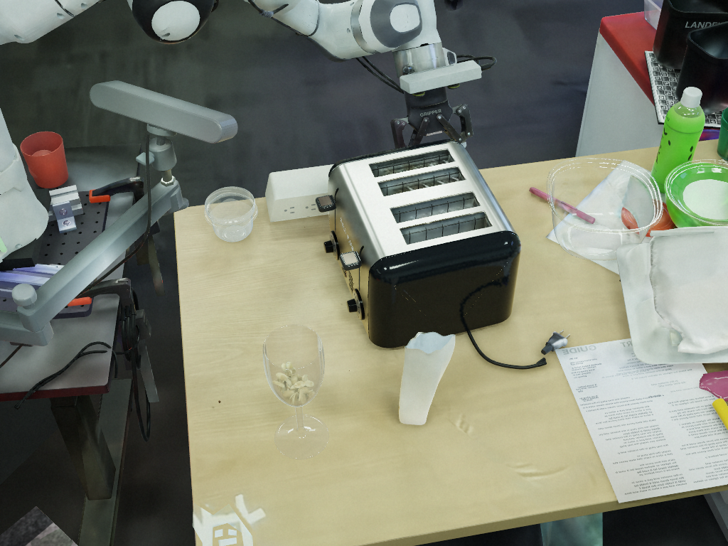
gripper aperture needed for the clear plastic bowl @ column 237, row 220 in m? Tell me briefly.
About 0.09 m.

How wide is the clear plastic container @ column 596, row 194 in m? Tell me briefly.
About 0.19 m.

i need the depth for the clear plastic bowl @ column 237, row 220
(Unit: m) Answer in a sentence.
It's roughly 1.63 m from the lens.

